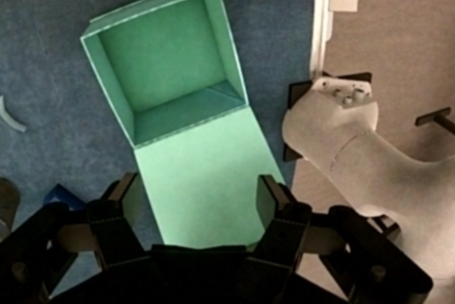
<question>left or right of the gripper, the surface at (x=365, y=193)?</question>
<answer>right</answer>
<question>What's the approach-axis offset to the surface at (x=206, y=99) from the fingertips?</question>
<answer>264 millimetres</answer>
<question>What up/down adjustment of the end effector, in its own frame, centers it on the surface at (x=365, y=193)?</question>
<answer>down by 92 millimetres</answer>
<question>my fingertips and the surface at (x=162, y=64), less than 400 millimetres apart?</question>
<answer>yep</answer>
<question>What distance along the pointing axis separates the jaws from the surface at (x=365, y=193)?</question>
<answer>153 millimetres</answer>
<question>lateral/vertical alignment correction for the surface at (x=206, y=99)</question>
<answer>right by 9 millimetres, up by 20 millimetres</answer>
